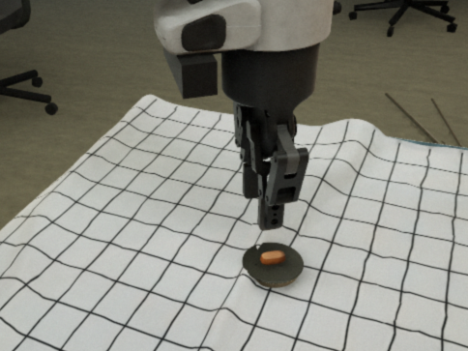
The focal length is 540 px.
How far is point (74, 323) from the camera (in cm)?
50.2
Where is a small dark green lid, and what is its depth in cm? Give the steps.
Pixel: (270, 256)
Endpoints: (242, 265), (303, 265)
Apparent size = 303 - 242 = 61 px
Real size ≈ 5.9 cm
Depth = focal length × real size / apparent size = 540 × 5.9 / 61 = 52.2 cm
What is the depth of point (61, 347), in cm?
48.0
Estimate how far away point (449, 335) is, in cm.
47.1
